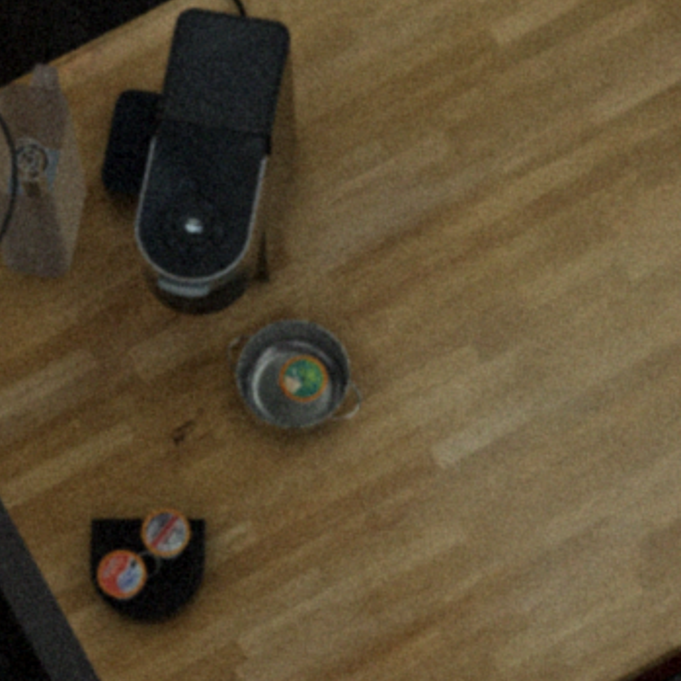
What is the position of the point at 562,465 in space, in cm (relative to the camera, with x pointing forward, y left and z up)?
(462.7, -23.7, -13.3)

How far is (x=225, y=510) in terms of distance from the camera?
15.146 feet

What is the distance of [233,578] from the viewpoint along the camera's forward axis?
4594 millimetres

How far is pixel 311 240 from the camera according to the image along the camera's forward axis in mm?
4707

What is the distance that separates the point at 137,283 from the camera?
15.400 feet

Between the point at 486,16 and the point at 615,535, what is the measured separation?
60.7cm

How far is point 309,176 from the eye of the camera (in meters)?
4.729

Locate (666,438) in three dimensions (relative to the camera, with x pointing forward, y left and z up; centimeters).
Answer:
(463.5, -34.8, -10.4)

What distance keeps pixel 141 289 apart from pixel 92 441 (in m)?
0.179

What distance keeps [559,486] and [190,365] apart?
418mm

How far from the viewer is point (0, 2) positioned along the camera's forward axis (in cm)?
558.9

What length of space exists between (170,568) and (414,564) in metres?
0.259

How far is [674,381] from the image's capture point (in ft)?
15.269

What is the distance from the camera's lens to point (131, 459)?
182.46 inches
